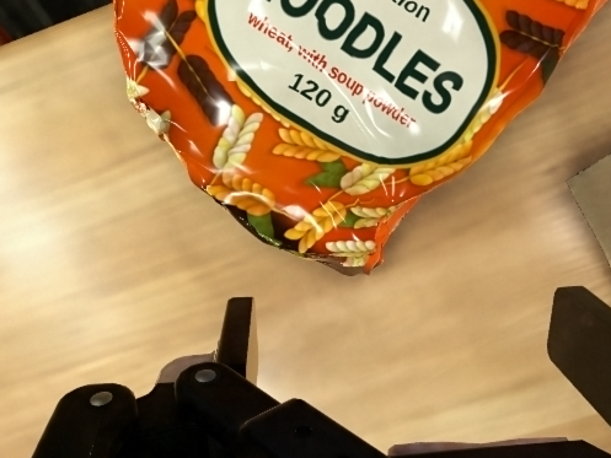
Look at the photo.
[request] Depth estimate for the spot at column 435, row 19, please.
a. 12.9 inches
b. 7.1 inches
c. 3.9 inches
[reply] b
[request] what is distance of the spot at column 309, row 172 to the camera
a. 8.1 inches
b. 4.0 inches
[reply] a
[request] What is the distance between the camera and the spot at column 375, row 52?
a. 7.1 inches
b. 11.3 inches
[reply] a
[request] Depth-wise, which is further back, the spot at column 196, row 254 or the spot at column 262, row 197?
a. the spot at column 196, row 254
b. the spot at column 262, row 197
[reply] a
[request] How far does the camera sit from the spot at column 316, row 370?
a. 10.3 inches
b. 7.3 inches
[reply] a
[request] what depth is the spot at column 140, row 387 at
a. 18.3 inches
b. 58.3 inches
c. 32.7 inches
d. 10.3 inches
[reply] d
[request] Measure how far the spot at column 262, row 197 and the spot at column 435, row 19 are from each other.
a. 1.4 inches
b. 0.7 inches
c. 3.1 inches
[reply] c
